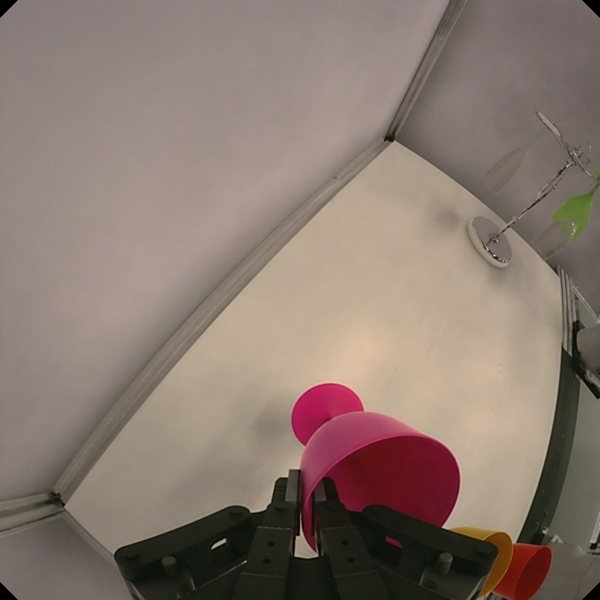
**Question:** Checking: how far is the wine glass rack at [496, 252] from my camera right now? Measure in mm.
**Answer:** About 564 mm

**Question:** Determine whether the clear champagne flute at [502, 177] is positioned at a distance of less than 750 mm from the camera.
**Answer:** Yes

**Question:** How much distance separates the camera from the spot at pixel [157, 193]? Measure in mm.
**Answer:** About 206 mm

